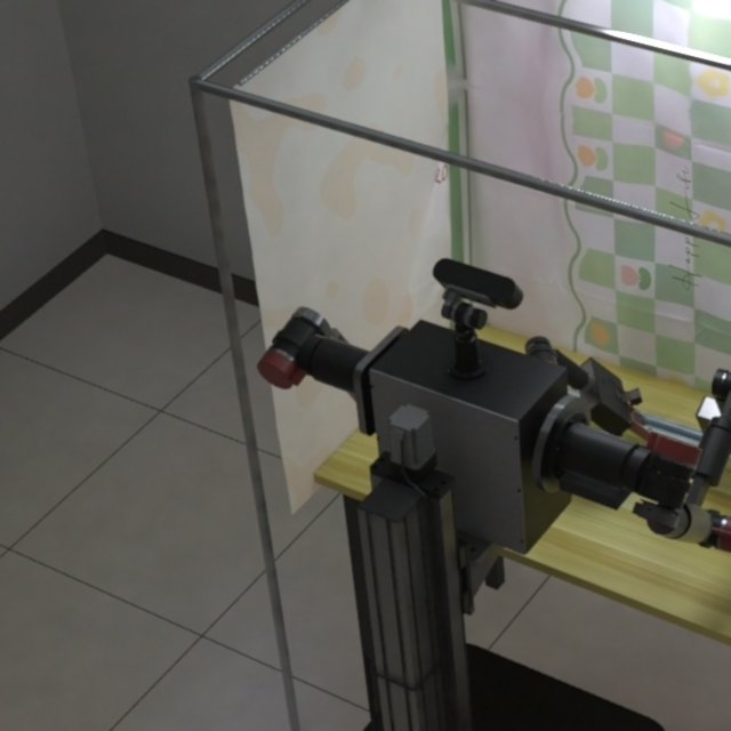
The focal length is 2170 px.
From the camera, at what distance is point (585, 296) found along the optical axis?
4.455m

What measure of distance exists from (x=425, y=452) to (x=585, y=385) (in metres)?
0.644

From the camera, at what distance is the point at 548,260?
445.3cm

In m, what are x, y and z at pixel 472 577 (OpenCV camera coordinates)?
(0.184, 0.365, 3.745)

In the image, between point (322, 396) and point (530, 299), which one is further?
point (530, 299)

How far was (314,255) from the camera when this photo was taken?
13.373ft

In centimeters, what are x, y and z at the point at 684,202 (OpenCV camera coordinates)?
(61.0, -31.1, 415.7)

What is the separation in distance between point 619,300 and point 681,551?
59.3cm

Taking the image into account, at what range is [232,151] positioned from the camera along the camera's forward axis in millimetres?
5725

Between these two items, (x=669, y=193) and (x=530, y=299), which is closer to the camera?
(x=669, y=193)

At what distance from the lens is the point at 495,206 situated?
4.464 m

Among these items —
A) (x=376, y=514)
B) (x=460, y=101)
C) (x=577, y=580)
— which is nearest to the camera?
(x=376, y=514)

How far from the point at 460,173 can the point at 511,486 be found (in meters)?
1.026

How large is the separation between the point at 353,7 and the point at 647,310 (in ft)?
2.993

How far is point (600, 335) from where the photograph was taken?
4.502 metres

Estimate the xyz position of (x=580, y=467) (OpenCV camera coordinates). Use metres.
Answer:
(0.352, 0.167, 3.559)

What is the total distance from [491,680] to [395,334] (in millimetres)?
977

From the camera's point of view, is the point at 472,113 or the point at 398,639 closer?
the point at 398,639

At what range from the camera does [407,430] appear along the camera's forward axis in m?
3.495

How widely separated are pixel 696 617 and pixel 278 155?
44.06 inches

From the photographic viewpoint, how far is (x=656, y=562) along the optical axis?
4.039m

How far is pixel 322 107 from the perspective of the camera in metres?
3.956

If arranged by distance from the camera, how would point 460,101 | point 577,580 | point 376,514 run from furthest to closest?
point 460,101, point 577,580, point 376,514
